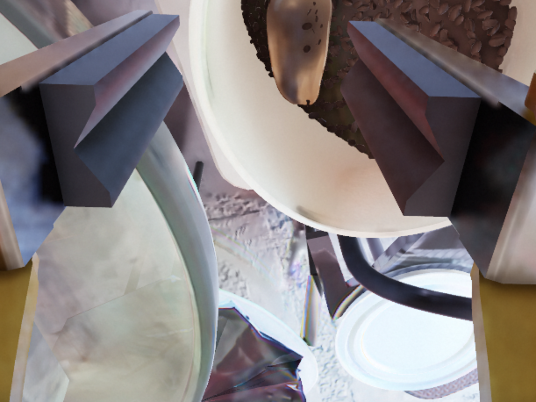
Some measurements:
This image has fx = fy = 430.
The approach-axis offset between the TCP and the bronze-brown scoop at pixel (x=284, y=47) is 293 millimetres.
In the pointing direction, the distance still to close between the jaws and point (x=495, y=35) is 206 millimetres.
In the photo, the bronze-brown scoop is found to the right of the gripper.
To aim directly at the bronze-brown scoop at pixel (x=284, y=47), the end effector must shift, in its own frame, down.
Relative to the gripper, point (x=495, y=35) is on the right.
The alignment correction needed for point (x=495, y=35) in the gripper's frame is 173 millimetres right and 33 millimetres down.
